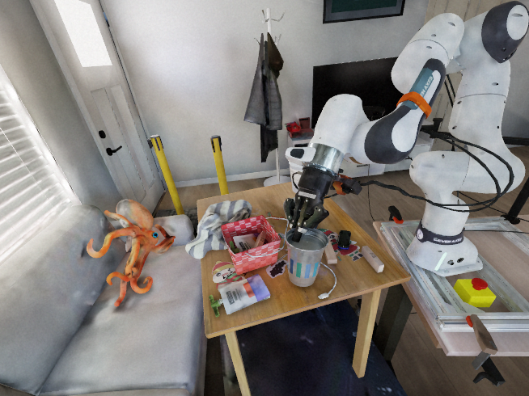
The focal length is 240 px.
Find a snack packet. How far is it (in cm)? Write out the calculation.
Pixel: (232, 303)
Edge pixels: (219, 303), (265, 285)
Size in the image = sqrt((265 - 219)^2 + (303 - 285)^2) = 49 px
Physical size ≈ 11.4 cm
Depth = focal length * physical size / size in the image = 240 * 11.4 / 49 = 55.8 cm
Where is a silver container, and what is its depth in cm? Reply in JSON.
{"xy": [305, 263], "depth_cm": 54.0}
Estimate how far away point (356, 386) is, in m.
0.863
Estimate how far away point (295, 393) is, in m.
0.860
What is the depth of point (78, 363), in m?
1.005
